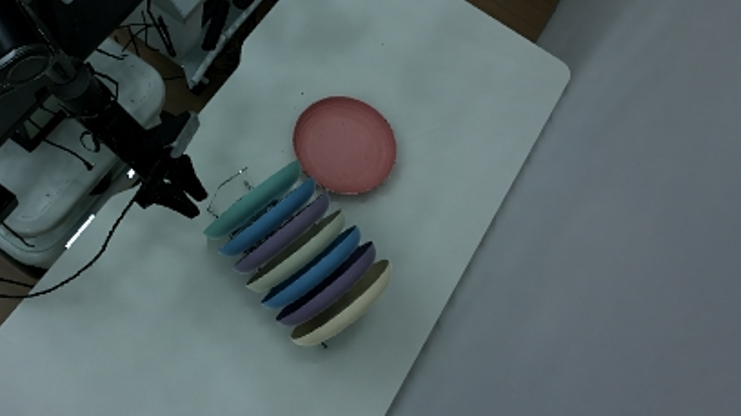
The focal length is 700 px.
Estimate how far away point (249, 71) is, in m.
1.37
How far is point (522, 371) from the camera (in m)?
0.77
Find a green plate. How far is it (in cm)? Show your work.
Position in the image: (251, 202)
Edge pixels: (207, 237), (301, 167)
Apparent span = sqrt((301 - 207)^2 + (237 - 167)^2) = 117 px
True span: about 18.8 cm
Depth = focal length * true span / apparent span = 700 * 18.8 / 117 = 112.5 cm
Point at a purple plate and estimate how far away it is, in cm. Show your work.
Position in the image: (300, 220)
Edge pixels: (239, 272), (330, 199)
Apparent span = sqrt((330 - 239)^2 + (272 - 199)^2) = 117 px
True span: about 18.3 cm
Depth = focal length * true span / apparent span = 700 * 18.3 / 117 = 109.5 cm
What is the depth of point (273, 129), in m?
1.32
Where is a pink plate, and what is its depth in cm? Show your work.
Position in the image: (327, 146)
Edge pixels: (292, 145), (395, 145)
Apparent span = 395 - 292 = 103 px
True span: about 19.8 cm
Depth = focal length * true span / apparent span = 700 * 19.8 / 103 = 134.6 cm
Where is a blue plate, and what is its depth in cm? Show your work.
Position in the image: (255, 227)
Edge pixels: (225, 255), (315, 183)
Apparent span = sqrt((315 - 225)^2 + (255 - 183)^2) = 115 px
True span: about 18.3 cm
Depth = focal length * true span / apparent span = 700 * 18.3 / 115 = 111.4 cm
